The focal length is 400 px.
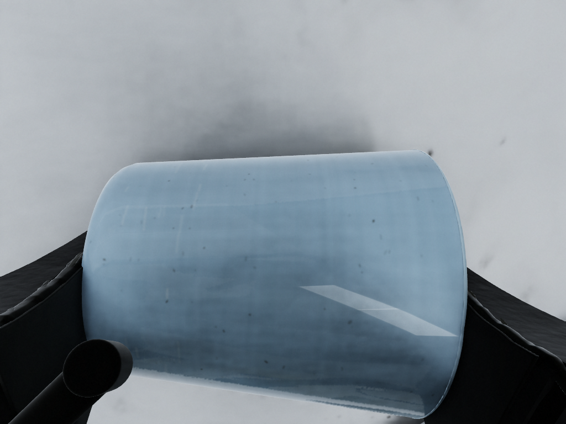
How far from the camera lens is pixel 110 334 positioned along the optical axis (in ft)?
0.28

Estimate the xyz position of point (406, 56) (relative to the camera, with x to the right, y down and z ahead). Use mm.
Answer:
(43, -54, 138)

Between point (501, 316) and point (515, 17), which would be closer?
point (501, 316)

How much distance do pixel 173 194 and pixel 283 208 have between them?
2.6cm

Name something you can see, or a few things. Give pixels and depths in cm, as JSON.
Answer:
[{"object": "light blue cup", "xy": [302, 273], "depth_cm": 8.2}]

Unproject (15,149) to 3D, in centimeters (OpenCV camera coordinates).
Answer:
(-8.7, -2.0, 12.9)

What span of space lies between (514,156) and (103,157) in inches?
6.20

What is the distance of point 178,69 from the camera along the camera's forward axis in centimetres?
12.7

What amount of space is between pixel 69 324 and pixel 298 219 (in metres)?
0.05

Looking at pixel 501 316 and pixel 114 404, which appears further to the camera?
pixel 114 404

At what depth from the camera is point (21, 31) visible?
116mm

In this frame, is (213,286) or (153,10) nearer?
(213,286)

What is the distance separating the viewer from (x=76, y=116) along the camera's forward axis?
128mm

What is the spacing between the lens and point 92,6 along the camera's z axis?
0.12m

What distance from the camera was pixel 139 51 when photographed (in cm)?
12.3

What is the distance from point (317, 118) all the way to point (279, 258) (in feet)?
0.24

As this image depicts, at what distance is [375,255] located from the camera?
8.2cm

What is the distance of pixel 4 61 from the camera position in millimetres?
118
